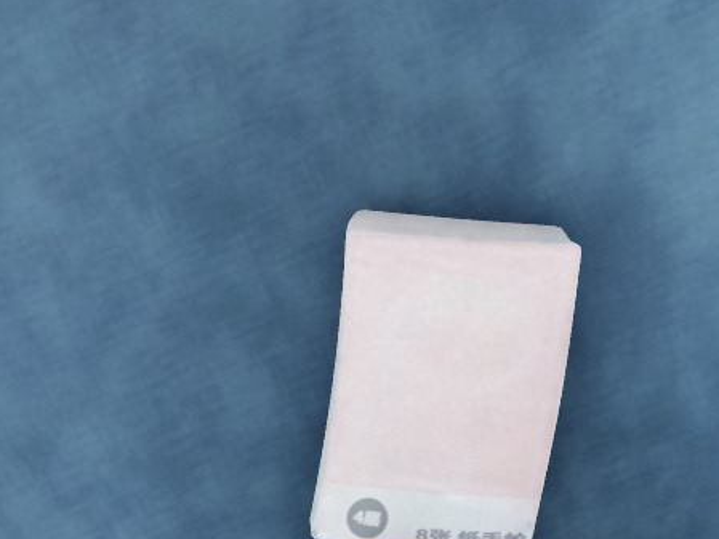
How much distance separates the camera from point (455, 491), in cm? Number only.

17.6

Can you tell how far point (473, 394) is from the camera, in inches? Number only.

6.8

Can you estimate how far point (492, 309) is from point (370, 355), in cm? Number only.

2.9

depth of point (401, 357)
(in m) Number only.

0.171

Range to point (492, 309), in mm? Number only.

168

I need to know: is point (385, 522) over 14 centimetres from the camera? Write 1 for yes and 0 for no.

1

